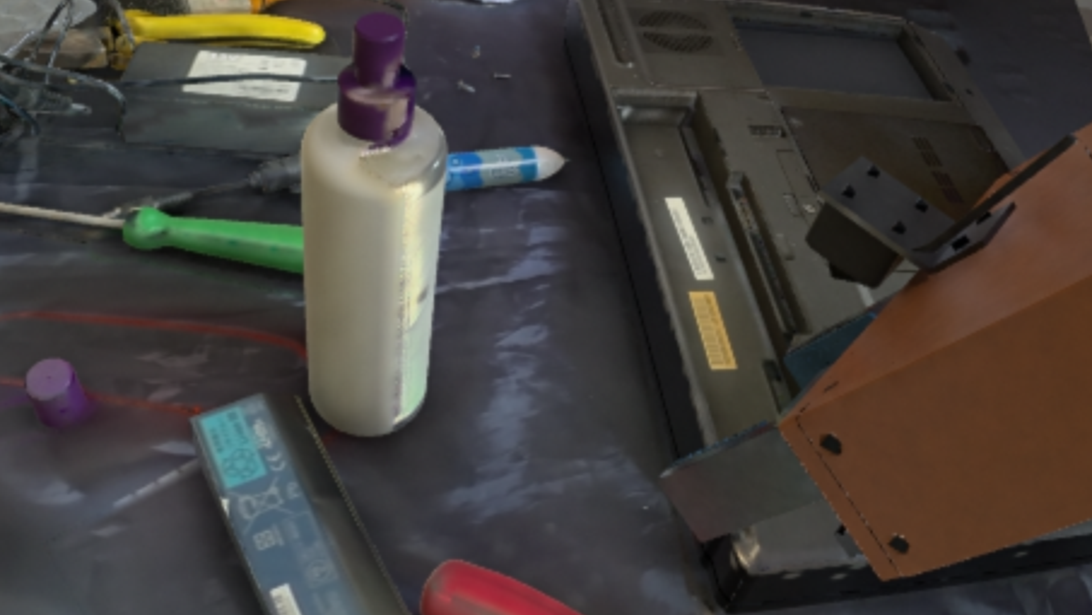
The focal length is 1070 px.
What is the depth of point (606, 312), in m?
0.478
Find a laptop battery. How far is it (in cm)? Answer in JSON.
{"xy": [251, 444], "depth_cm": 37.3}
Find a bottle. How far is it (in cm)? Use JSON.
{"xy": [377, 293], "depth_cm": 34.8}
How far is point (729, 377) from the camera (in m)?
0.433
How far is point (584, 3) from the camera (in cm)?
56.9
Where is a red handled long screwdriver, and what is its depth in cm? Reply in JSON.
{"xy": [502, 608], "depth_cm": 34.2}
